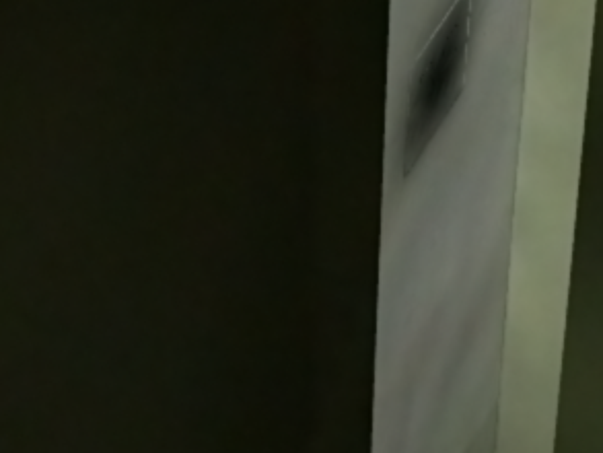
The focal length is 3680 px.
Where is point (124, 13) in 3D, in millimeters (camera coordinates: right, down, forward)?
(-90, -108, 1864)

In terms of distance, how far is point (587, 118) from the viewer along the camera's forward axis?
7.368ft

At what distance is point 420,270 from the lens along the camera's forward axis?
3087mm

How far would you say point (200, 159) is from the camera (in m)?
2.042

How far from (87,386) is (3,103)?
276 millimetres

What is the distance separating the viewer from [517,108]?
3.212 metres

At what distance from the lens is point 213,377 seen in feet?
7.167

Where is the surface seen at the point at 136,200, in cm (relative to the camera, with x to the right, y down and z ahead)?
(-8.8, -1.4, 196.7)

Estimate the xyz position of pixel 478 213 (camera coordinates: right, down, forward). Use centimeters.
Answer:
(15.4, -1.2, 320.2)

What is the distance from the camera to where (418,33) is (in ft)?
9.383

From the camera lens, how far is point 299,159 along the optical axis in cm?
220.6

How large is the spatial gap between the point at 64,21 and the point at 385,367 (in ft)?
4.328

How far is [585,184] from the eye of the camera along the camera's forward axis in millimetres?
2283

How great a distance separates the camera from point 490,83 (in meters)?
3.104

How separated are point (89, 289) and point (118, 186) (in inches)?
2.25
